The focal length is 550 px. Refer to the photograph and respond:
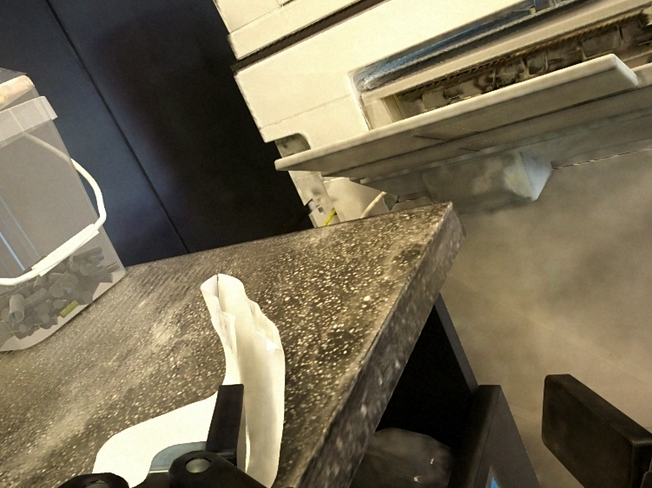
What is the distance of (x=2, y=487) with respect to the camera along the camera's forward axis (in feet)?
1.11

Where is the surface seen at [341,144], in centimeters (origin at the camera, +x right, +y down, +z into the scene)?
(1.3, -8.8, 48.1)

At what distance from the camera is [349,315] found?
0.35 meters

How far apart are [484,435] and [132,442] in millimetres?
299

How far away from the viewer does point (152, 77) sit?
1.02 metres

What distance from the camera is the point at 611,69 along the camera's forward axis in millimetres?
364

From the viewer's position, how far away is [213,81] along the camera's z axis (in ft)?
3.79

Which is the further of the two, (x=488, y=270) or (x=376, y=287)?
(x=488, y=270)

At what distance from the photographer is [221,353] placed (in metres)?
0.38

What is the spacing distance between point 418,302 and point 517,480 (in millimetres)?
242

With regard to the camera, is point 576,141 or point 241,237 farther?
point 241,237

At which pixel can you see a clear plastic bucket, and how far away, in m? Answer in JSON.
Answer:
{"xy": [3, 183], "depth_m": 0.526}

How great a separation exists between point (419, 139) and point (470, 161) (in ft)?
0.57

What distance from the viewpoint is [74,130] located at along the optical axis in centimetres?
86.3

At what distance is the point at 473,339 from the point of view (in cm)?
93.7

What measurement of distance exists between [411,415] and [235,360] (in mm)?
371

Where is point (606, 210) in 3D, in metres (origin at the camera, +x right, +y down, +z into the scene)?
(0.359, -0.044, 0.734)

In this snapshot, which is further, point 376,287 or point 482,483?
point 482,483
